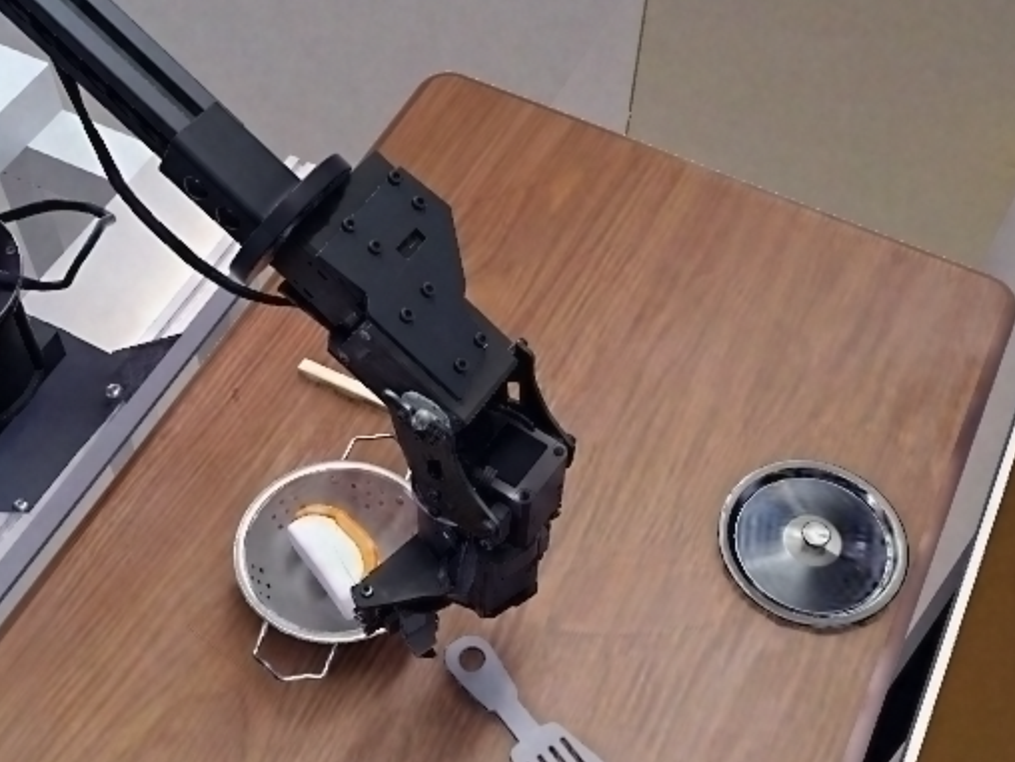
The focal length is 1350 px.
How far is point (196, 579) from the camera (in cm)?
66.4
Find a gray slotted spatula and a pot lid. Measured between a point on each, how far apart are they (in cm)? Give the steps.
Gray slotted spatula: at (486, 683), depth ≈ 63.9 cm
Pot lid: at (802, 573), depth ≈ 68.2 cm
Difference in the image plane ≈ 16.5 cm
Depth difference = 68.2 − 63.9 = 4.3 cm
Distance = √(difference in the image plane² + depth difference²) = √(16.5² + 4.3²) = 17.1 cm
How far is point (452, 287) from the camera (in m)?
0.441
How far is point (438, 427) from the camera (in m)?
0.439
